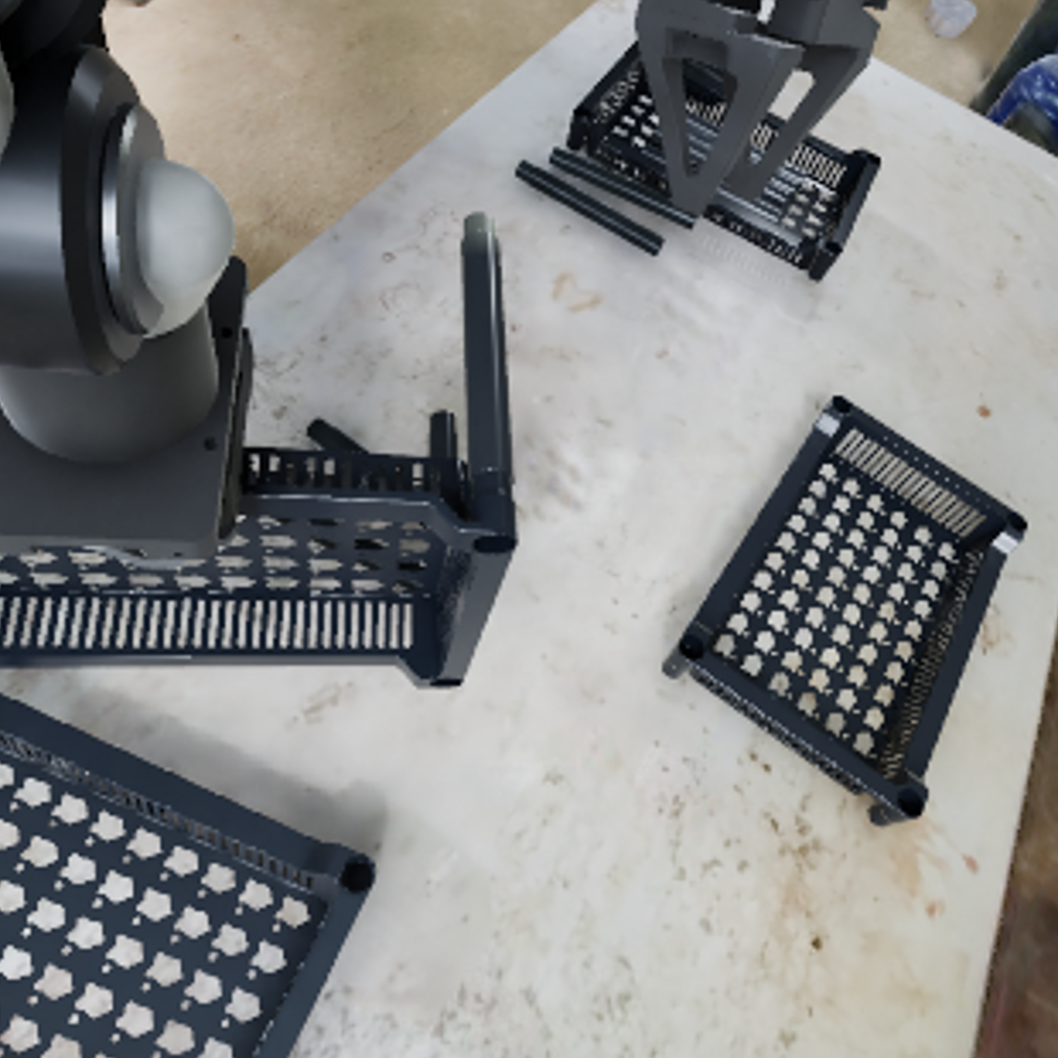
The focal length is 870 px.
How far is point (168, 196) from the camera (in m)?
0.155
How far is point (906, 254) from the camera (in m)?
0.828
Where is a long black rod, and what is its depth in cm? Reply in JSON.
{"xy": [592, 206], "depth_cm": 72.2}
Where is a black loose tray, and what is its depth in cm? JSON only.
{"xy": [848, 186], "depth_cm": 83.6}
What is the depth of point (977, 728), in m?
0.581
